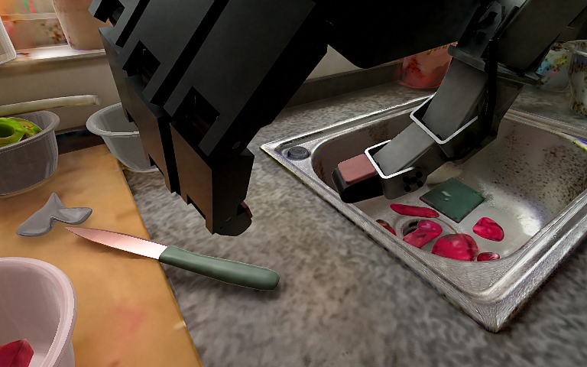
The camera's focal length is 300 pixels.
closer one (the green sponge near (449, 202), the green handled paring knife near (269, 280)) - The green handled paring knife
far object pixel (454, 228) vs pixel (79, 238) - Pixel (454, 228)
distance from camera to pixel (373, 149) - 0.211 m
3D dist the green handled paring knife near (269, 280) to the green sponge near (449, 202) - 0.479 m
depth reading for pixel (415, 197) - 0.625 m
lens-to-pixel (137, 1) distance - 0.120 m
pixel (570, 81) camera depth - 0.560 m
